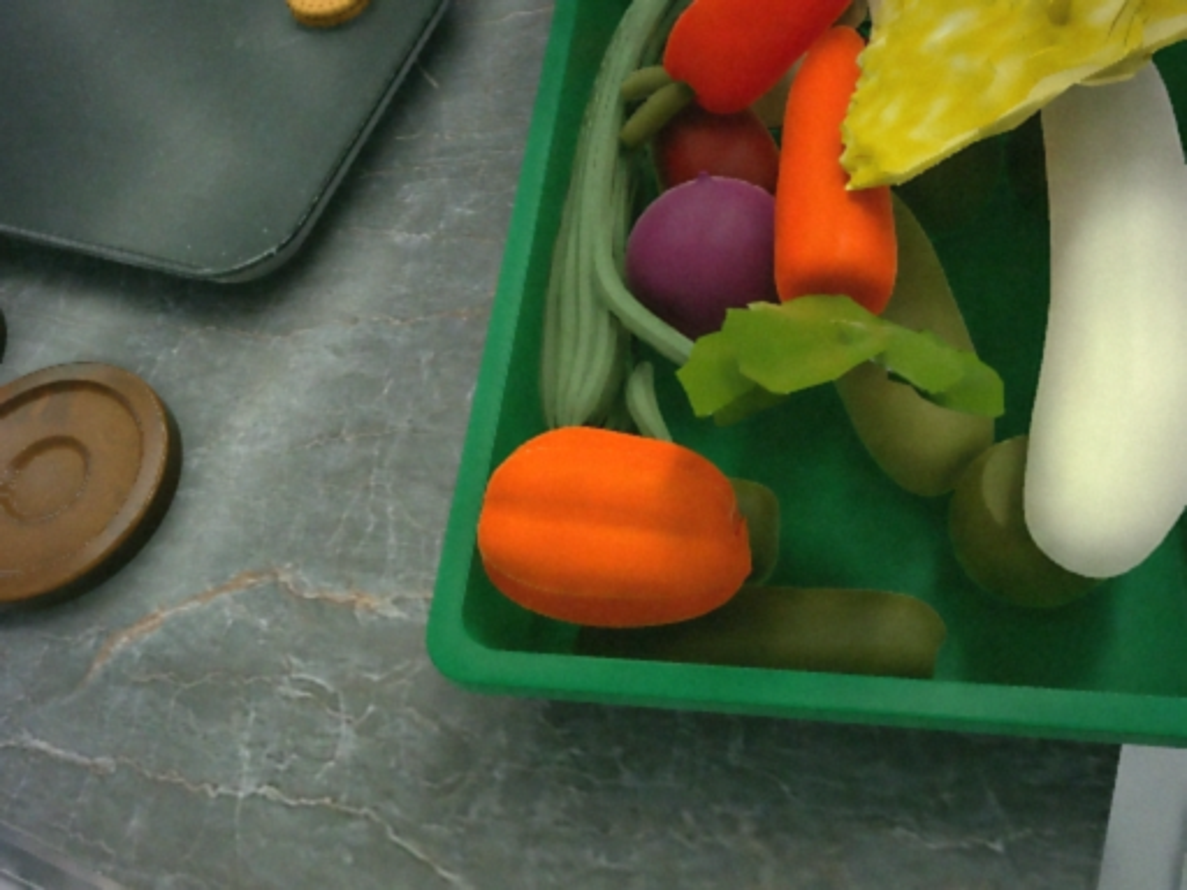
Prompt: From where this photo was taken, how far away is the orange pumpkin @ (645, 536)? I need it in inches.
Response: 11.4 inches

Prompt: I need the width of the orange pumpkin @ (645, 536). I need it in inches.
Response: 3.1 inches

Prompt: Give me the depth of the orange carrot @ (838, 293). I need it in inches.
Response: 12.3 inches

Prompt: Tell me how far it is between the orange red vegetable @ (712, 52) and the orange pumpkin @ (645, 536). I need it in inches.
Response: 7.6 inches

